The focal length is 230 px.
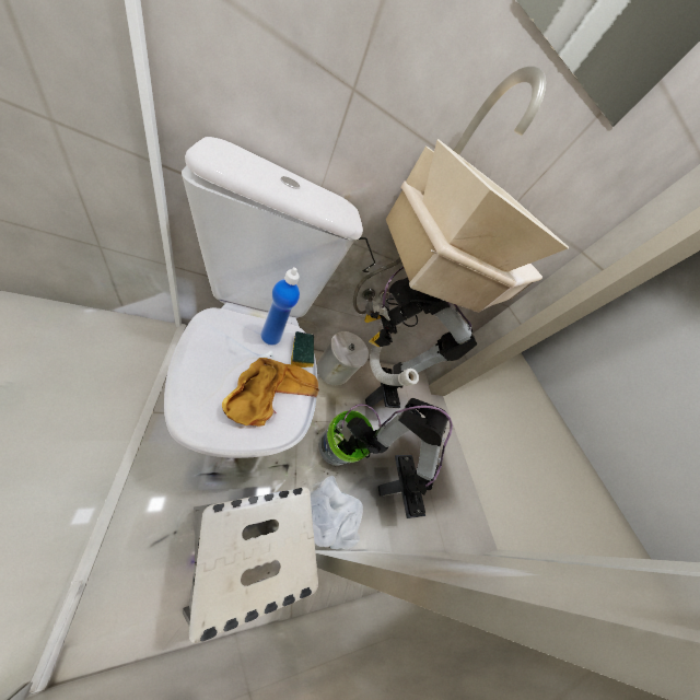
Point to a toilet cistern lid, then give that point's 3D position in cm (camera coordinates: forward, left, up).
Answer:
[331, 217], at (56.5, 4.4, 32.2)

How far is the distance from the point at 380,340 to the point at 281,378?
33.6cm

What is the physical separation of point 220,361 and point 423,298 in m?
0.62

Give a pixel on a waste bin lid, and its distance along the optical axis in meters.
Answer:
[342,346], 1.126 meters

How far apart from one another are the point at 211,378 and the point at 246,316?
0.23m

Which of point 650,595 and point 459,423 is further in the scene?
point 459,423

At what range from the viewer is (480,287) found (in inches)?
23.43

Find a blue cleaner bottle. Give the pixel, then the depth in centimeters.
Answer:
(290,294), 54.4 centimeters

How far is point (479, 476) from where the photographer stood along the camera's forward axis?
4.407 ft

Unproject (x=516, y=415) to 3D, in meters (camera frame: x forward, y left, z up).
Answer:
(1.861, -1.334, -0.521)

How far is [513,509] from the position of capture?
1.32 meters

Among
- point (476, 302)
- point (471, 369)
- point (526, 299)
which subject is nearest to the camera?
point (476, 302)

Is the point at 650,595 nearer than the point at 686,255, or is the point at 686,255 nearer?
the point at 650,595

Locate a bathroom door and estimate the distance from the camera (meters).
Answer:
[657, 656], 0.164 meters

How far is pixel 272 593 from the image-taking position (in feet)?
1.64

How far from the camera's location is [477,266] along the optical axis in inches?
21.29

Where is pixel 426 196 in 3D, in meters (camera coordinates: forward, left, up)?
(0.621, -0.203, 0.410)

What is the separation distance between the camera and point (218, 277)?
668 millimetres

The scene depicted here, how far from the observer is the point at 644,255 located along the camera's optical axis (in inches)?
31.33

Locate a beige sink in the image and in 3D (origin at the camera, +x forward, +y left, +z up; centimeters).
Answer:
(491, 243), at (51.4, -31.3, 23.5)

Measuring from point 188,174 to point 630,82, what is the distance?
1055 millimetres

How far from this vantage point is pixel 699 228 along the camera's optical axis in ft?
2.31
